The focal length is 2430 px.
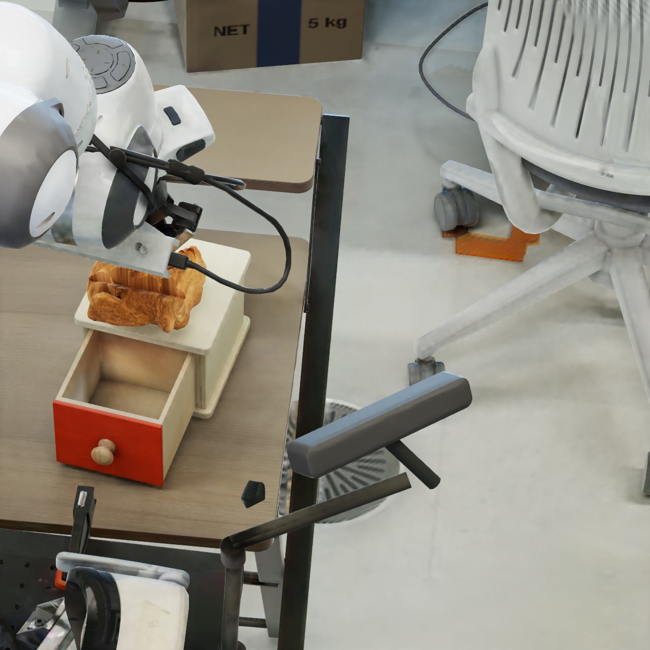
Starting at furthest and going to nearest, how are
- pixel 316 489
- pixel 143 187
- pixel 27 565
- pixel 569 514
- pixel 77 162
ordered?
pixel 569 514 > pixel 316 489 > pixel 27 565 > pixel 143 187 > pixel 77 162

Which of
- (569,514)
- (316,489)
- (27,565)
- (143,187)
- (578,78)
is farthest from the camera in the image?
(569,514)

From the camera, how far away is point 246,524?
96.87 inches

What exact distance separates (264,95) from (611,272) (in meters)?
0.955

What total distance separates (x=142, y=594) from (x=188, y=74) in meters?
1.995

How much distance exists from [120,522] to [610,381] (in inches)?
50.69

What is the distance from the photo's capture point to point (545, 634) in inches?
128.29

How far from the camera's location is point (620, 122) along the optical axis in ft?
10.318

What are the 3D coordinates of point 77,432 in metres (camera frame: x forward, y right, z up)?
(2.456, -0.250, -0.109)

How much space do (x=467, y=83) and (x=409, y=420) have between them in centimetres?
200.8

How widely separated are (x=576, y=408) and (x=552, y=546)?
26.1 centimetres

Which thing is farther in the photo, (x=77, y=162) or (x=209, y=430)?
(x=209, y=430)

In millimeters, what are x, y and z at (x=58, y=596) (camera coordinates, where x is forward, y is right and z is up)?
(2301, -253, -257)

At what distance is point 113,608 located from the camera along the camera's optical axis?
210.7 centimetres

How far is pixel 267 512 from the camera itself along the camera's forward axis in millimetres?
2473

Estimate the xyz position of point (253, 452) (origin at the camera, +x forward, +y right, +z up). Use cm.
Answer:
(252.8, -7.4, -13.3)

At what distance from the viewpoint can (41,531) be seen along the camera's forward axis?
246.1 centimetres

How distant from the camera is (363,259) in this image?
146.81 inches

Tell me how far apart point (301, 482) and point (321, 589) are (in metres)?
0.541

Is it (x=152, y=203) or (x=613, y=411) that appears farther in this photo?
(x=613, y=411)

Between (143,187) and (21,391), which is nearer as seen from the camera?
(143,187)

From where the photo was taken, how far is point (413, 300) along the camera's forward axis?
3.673m

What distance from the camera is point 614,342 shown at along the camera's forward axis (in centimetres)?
362.9
